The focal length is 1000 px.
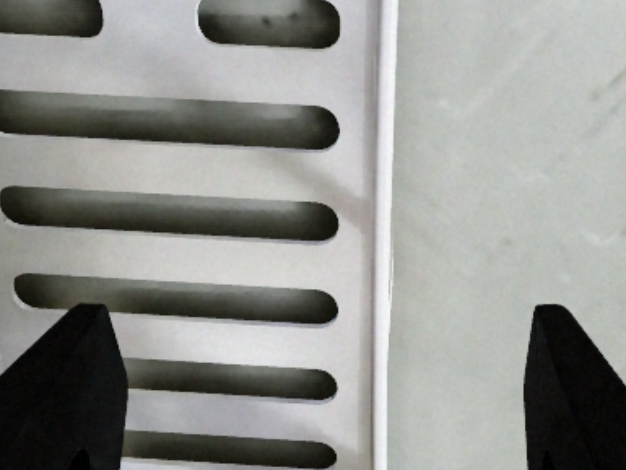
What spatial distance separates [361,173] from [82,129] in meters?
0.055

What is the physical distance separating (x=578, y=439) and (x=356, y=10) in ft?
0.360

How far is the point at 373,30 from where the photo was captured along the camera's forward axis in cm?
17.4

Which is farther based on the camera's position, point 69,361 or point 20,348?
point 20,348

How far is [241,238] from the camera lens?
7.80 inches

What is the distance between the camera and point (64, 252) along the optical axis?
20.3 centimetres

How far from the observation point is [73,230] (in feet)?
0.661

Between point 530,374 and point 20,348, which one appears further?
point 20,348

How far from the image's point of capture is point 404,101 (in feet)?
0.607

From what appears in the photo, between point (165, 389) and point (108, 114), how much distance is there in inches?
2.52

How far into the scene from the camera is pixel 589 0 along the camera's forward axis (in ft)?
0.565

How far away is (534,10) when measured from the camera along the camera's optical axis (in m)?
0.174

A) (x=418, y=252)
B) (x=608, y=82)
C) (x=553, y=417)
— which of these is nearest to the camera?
(x=553, y=417)

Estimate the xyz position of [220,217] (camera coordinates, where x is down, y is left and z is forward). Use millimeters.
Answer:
(-4, 18, 201)

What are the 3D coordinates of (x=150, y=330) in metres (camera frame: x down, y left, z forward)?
(0.020, 0.034, 0.209)

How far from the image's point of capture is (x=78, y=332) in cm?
9.8

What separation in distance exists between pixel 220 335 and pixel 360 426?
0.036 m
